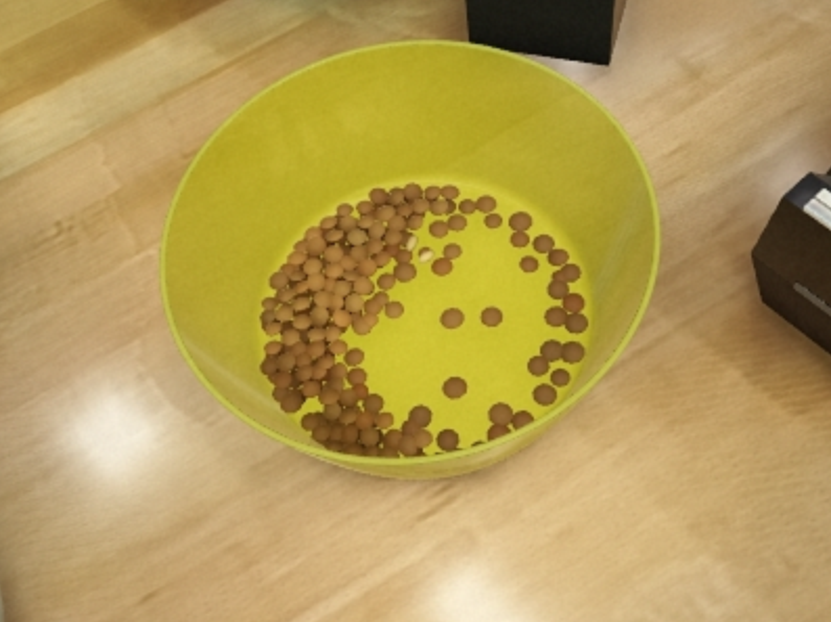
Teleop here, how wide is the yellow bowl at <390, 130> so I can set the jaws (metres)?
0.119
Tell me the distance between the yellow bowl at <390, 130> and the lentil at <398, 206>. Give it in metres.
0.022
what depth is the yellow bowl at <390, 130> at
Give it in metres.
0.298
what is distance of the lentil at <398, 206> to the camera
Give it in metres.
0.303
